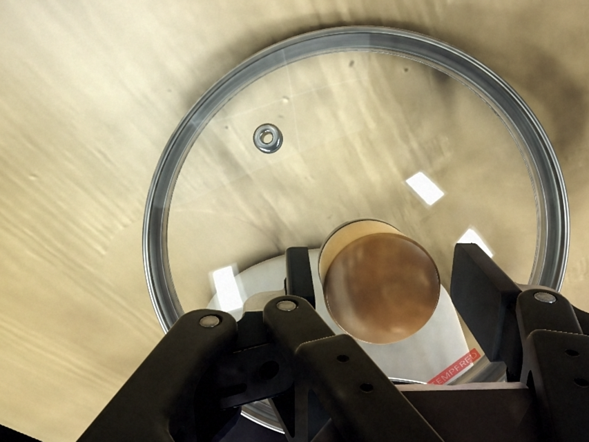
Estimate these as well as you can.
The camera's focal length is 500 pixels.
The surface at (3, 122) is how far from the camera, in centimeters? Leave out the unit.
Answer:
21.0
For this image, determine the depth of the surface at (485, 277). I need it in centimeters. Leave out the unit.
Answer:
14.0
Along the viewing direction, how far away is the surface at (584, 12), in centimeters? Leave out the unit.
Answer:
18.6
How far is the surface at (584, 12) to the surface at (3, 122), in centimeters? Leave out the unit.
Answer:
23.5
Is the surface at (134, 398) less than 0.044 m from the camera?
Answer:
No.
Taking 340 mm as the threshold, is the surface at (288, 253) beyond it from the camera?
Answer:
No.
